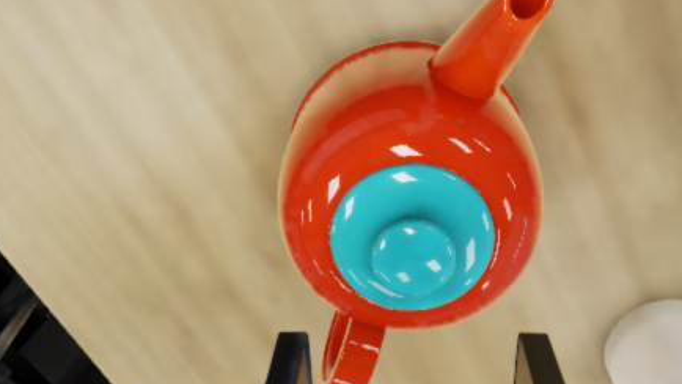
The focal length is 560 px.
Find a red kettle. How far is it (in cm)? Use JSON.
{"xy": [456, 96], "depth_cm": 19.1}
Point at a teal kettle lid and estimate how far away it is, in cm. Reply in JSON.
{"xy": [417, 210], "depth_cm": 18.5}
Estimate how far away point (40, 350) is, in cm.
131.4
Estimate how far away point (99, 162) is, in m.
0.28
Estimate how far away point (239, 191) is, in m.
0.28
